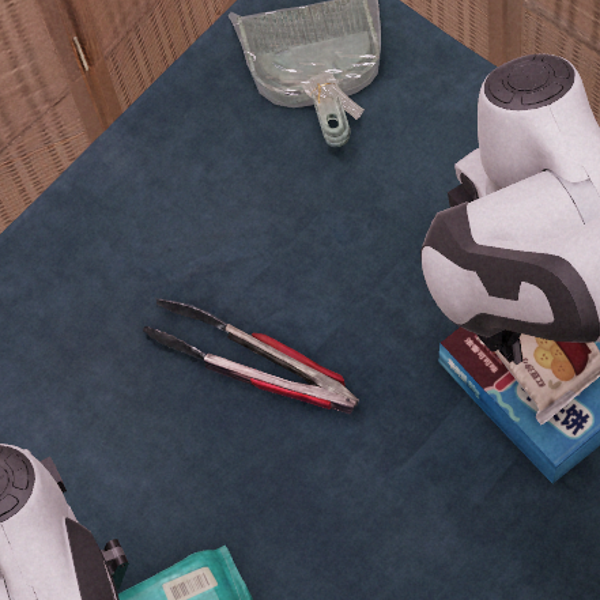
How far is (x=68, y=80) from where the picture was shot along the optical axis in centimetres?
225.3

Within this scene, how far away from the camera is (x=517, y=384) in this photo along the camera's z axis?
5.084 ft

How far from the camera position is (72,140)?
93.42 inches

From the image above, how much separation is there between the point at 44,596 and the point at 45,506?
66 millimetres

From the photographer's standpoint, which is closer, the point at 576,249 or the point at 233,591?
the point at 576,249

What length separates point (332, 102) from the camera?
1714mm

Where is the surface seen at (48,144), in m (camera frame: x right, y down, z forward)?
(-0.359, -0.221, 2.351)

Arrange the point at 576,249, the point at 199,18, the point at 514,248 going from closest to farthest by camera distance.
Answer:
the point at 576,249
the point at 514,248
the point at 199,18

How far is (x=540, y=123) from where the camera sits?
1.206 metres

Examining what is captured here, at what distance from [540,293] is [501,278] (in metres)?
0.053

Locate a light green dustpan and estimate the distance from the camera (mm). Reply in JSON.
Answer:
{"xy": [297, 41], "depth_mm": 1768}

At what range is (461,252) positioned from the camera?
1167 mm

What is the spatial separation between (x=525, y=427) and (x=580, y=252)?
526 mm

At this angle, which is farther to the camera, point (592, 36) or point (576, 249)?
point (592, 36)

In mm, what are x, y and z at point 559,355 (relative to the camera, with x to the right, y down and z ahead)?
(243, 52, 1533)

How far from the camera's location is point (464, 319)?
47.45 inches

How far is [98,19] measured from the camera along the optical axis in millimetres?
2232

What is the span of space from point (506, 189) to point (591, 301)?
0.701 feet
